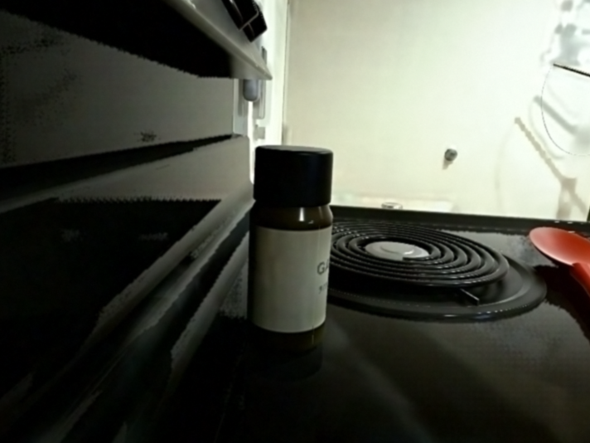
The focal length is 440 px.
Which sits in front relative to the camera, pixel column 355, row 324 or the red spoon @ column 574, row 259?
pixel column 355, row 324
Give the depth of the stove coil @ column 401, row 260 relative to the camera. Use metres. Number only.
0.359
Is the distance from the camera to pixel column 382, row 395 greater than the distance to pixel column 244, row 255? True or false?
false
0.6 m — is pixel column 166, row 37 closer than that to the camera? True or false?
true
